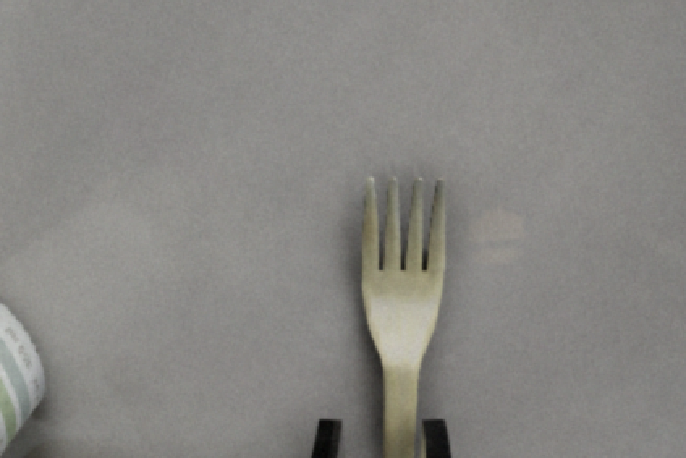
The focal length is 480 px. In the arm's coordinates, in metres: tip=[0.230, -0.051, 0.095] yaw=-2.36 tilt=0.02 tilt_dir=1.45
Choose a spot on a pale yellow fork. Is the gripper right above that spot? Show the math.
Pale yellow fork: pixel (408, 311)
Where the gripper would land: (383, 413)
Error right in the image ≈ 0.008 m
Error up in the image ≈ 0.043 m
Image right, in the arm's axes = (cos(yaw), sin(yaw)) = (cos(-2.36), sin(-2.36)) = (-0.710, -0.704)
Image up, in the arm's axes = (-sin(yaw), cos(yaw)) = (0.704, -0.710)
Move = error right · image right + error up · image up = 0.008 · (-0.710, -0.704) + 0.043 · (0.704, -0.710) = (0.025, -0.036) m
Target = tip + move = (0.230, -0.051) + (0.025, -0.036) = (0.255, -0.087) m
Length of the move = √(0.025² + (-0.036)²) = 0.044 m
Lined up (within 0.02 m)? 0.044 ≥ 0.02, so no
